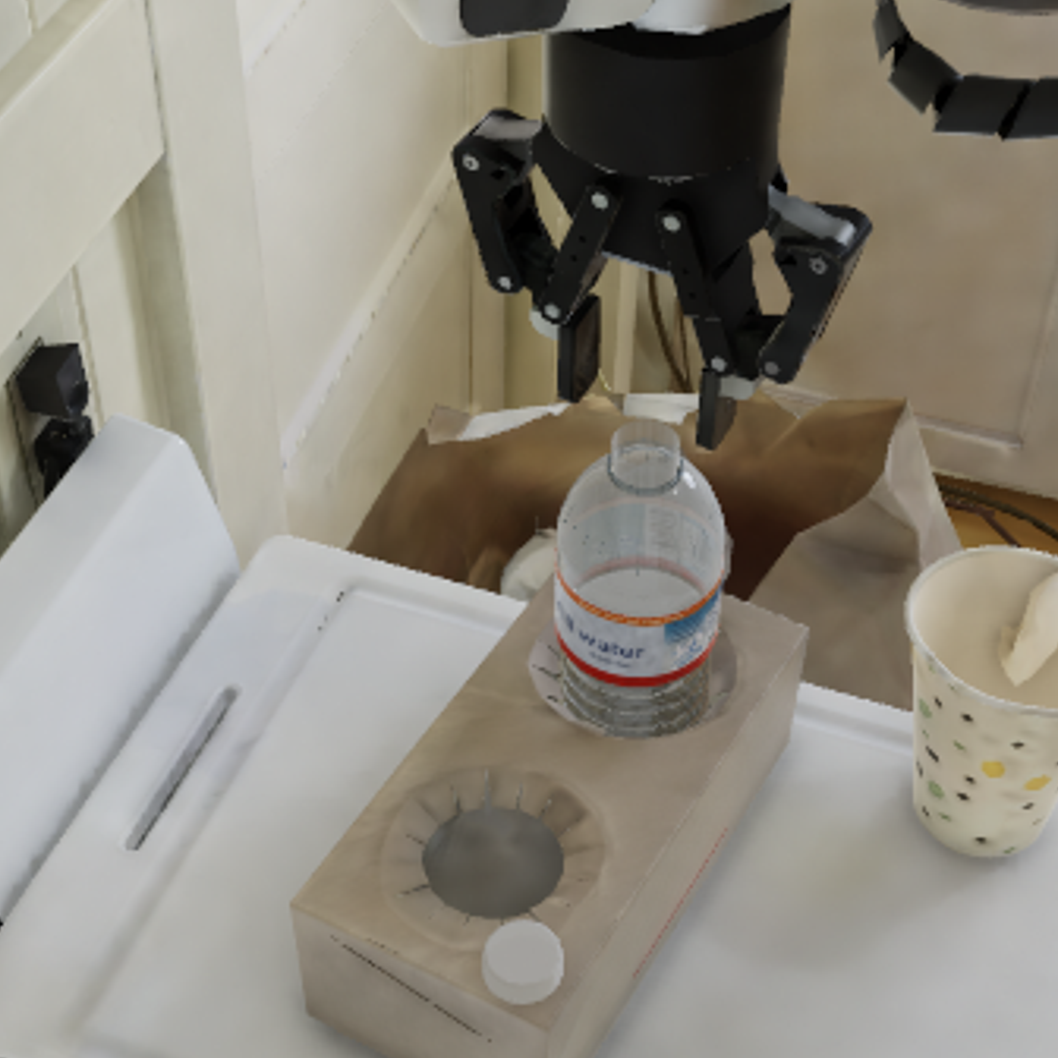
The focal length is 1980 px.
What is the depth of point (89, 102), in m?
0.865
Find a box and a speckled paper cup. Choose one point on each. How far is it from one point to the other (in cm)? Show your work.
Box: at (615, 854), depth ≈ 73.2 cm
Speckled paper cup: at (1012, 757), depth ≈ 77.2 cm
Gap across the image ≈ 15.8 cm
Depth gap = 77.2 − 73.2 = 4.0 cm
Straight-line distance = √(gap across the image² + depth gap²) = √(15.8² + 4.0²) = 16.3 cm
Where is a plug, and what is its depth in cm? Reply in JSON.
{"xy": [48, 373], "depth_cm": 87.0}
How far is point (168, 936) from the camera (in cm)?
79.5
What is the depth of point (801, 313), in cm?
63.3
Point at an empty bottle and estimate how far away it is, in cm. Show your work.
Position in the image: (606, 580)
Opposite edges: (554, 579), (720, 579)
Size in pixels = 720 − 554 = 166 px
Physical size ≈ 6.3 cm
Depth = focal length × physical size / size in pixels = 1980 × 6.3 / 166 = 75.1 cm
